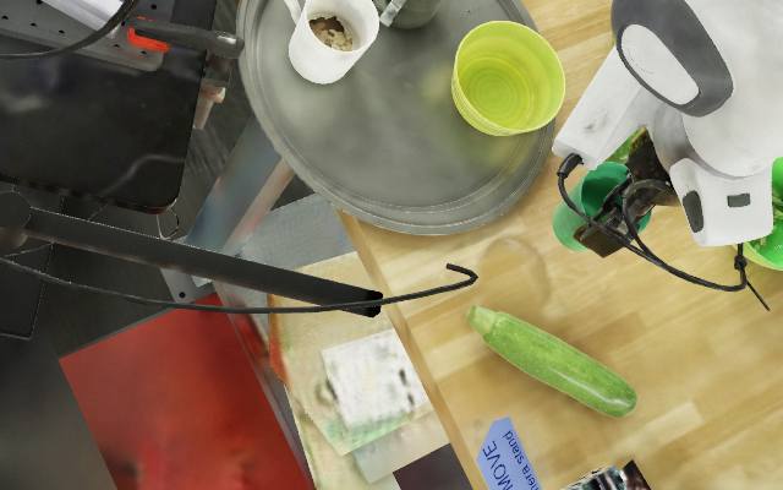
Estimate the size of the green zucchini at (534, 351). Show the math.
True span ≈ 19.0 cm
Edge pixels: (466, 315), (636, 406)
Apparent span = √((636 - 466)² + (406 - 315)²) = 193 px
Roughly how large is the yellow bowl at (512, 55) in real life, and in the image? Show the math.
True span ≈ 12.1 cm
Edge pixels: (508, 21), (508, 135)
Apparent span = 135 - 21 = 114 px
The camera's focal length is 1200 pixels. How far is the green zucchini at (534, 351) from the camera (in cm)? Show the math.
Depth = focal length × true span / apparent span = 1200 × 19.0 / 193 = 118.1 cm
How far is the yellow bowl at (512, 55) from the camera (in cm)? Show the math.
Depth = focal length × true span / apparent span = 1200 × 12.1 / 114 = 127.4 cm
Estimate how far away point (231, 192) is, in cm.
153.6
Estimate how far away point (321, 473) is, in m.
1.598
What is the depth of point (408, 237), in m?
1.174
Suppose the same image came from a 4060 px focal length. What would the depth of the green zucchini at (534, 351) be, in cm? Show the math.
Depth = focal length × true span / apparent span = 4060 × 19.0 / 193 = 399.7 cm
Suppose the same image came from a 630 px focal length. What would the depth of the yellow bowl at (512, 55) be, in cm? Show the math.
Depth = focal length × true span / apparent span = 630 × 12.1 / 114 = 66.9 cm
